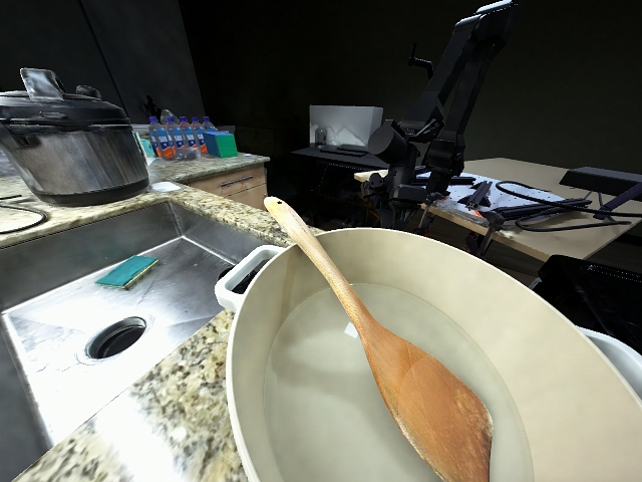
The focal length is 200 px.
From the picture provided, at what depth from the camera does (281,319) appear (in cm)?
22.3

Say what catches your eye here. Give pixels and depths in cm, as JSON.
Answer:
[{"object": "water bottle", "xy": [171, 130], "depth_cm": 103.4}, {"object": "wooden spatula", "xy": [384, 350], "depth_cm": 18.9}]

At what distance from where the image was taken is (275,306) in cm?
20.7

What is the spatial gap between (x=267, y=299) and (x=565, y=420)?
231 mm

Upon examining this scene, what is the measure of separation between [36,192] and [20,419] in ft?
1.722

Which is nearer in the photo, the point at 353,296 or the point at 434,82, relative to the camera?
the point at 353,296

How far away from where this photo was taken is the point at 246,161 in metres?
1.074

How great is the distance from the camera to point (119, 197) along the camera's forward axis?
0.560 meters

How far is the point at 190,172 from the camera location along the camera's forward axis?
854 millimetres

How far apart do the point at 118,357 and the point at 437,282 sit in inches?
21.93

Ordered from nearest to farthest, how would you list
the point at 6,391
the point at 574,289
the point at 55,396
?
the point at 574,289 → the point at 6,391 → the point at 55,396

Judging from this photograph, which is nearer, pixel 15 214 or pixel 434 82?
pixel 434 82

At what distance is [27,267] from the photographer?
1.439ft

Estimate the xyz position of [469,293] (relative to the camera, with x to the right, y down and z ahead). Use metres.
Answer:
(0.163, 0.058, 0.215)

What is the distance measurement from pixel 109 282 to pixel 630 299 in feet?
3.079

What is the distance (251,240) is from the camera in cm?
49.3

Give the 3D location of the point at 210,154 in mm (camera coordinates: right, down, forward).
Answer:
(-673, -527, 1198)

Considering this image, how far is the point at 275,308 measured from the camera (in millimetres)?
207
